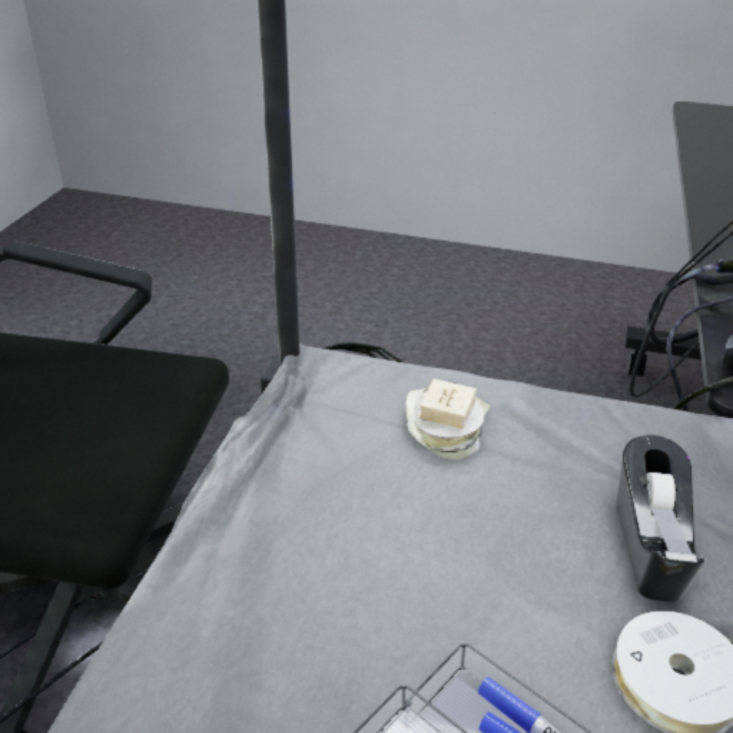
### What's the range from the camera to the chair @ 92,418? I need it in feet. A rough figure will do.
4 feet

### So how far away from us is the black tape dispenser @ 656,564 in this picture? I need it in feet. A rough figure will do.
2 feet

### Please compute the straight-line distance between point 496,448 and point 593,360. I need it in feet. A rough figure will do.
5 feet

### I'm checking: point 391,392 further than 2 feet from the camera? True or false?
True

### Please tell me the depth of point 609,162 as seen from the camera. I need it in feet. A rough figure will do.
8 feet

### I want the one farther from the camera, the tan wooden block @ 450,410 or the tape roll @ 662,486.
The tan wooden block

